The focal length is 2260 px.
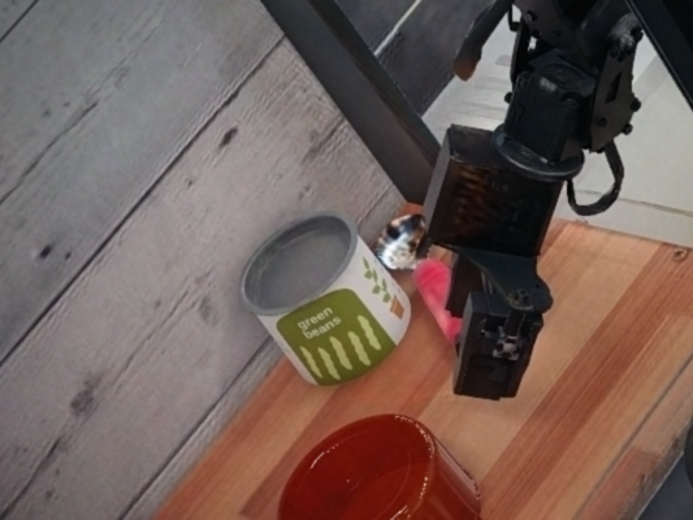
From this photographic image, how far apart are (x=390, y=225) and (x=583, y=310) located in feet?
0.460

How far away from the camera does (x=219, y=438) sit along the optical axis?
3.556 feet

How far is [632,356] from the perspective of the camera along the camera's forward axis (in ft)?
3.182

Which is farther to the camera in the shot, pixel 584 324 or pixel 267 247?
pixel 267 247

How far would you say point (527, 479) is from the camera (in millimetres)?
953

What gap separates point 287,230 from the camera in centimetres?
107.7

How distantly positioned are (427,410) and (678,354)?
0.407 ft

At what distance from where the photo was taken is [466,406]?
1.005 metres

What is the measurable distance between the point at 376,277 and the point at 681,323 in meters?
0.156

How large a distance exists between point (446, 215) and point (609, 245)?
14.9cm

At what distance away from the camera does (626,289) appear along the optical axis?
1.002 metres

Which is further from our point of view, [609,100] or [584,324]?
[584,324]

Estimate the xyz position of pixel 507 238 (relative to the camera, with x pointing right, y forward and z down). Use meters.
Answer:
(0.065, 0.913, -0.009)

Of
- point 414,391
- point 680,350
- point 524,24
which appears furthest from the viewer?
point 414,391

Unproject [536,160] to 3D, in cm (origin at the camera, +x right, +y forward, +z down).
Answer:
(7.5, 89.3, -3.9)

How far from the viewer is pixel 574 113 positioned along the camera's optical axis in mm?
875

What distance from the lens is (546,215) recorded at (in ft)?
2.975

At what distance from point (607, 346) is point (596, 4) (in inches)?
8.03

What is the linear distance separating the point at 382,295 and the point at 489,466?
119 millimetres

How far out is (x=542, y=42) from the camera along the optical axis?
35.39 inches

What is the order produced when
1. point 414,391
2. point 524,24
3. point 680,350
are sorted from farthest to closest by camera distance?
1. point 414,391
2. point 680,350
3. point 524,24

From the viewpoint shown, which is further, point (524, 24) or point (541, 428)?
point (541, 428)

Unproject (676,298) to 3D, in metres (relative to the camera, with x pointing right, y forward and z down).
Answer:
(0.144, 0.981, 0.017)
